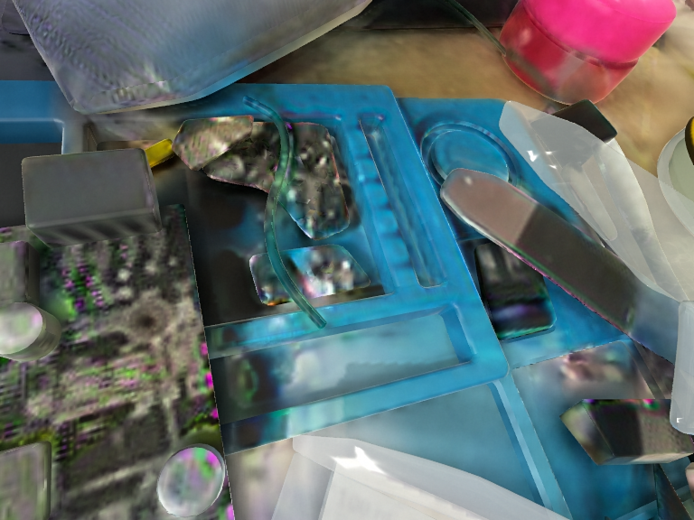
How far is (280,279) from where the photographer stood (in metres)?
0.08

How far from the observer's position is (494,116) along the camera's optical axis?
0.13m

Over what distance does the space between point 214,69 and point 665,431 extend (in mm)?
118

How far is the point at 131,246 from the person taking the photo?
0.07m

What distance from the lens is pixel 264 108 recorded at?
0.10 meters

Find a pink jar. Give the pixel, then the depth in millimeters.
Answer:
(589, 81), 134 millimeters

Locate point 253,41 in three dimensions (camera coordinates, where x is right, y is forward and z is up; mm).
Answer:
(-21, 87, 50)

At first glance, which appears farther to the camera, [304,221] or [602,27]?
[602,27]

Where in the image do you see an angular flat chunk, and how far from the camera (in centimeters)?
(215, 140), 8.8 centimeters

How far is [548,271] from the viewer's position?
9.4 centimetres

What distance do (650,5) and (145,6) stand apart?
0.15 meters

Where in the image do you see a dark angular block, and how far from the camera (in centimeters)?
(626, 421), 7.6 centimeters

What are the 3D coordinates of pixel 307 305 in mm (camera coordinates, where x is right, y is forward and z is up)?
(-8, 76, -9)

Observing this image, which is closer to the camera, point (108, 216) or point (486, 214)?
point (108, 216)

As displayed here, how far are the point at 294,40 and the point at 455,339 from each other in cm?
8.4

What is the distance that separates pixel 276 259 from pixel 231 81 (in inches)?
1.91

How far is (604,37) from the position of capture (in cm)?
12.3

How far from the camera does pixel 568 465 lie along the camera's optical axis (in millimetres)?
81

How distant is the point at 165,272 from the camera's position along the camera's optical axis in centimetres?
6.7

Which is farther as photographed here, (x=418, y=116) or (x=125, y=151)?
(x=418, y=116)
